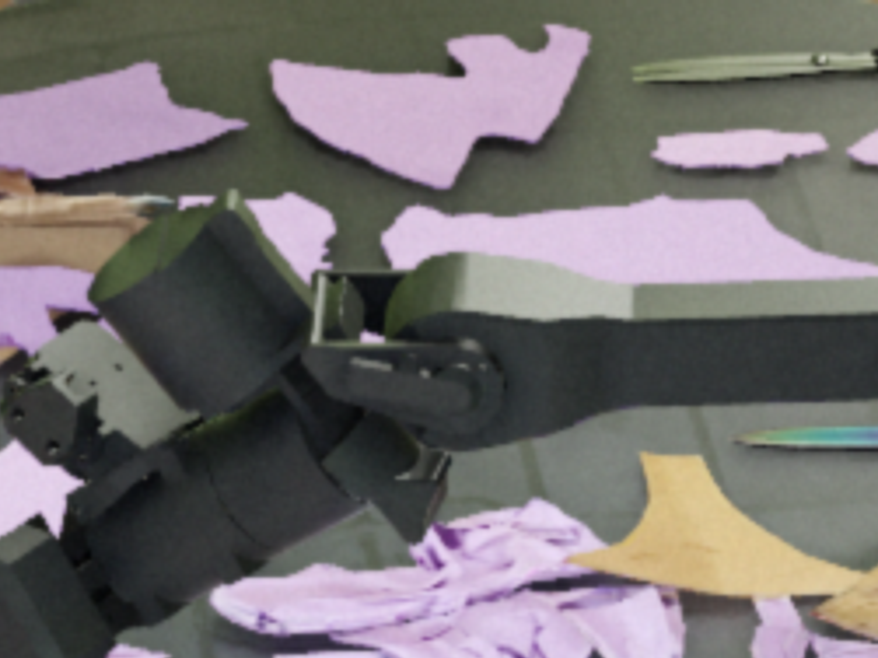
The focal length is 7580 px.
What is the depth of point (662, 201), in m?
3.897
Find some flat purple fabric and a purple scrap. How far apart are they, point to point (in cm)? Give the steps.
Flat purple fabric: pixel (103, 110), depth ≈ 401.9 cm
Purple scrap: pixel (425, 134), depth ≈ 397.1 cm
Offset across the image ≈ 16.8 cm
Depth offset = 401.9 - 397.1 = 4.8 cm
Total distance = √(offset across the image² + depth offset²) = √(16.8² + 4.8²) = 17.5 cm
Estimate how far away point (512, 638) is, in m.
3.452
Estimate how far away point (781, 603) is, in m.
3.503
